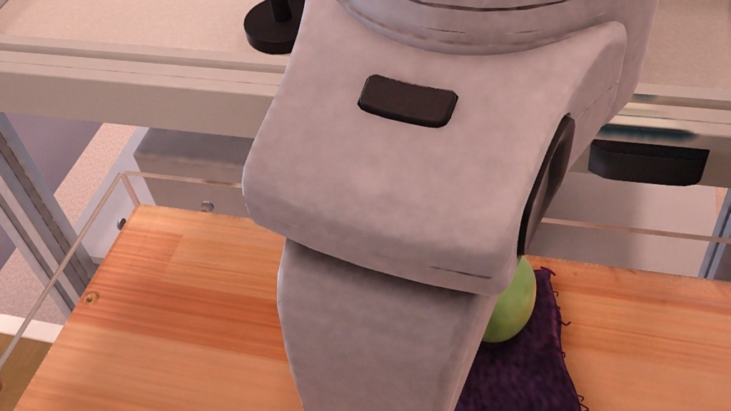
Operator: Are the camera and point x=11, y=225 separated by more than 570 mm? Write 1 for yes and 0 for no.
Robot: 1
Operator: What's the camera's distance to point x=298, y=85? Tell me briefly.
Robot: Roughly 183 mm from the viewpoint.
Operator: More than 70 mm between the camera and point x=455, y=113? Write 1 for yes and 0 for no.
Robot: 1
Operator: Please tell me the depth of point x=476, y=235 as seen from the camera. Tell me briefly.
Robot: Roughly 159 mm.
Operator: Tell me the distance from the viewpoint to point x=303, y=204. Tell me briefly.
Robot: The camera is 170 mm from point x=303, y=204.
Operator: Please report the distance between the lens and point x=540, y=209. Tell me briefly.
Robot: Approximately 179 mm.
